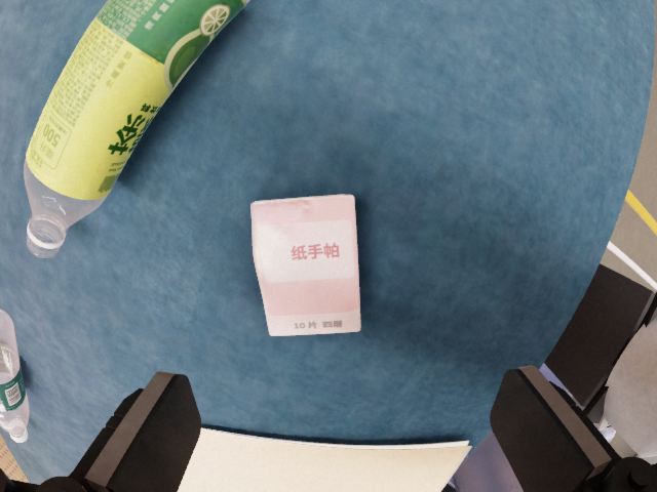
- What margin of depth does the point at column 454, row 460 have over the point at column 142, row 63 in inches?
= 5
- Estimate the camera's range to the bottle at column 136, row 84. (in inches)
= 4
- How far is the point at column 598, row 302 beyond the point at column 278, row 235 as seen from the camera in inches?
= 4
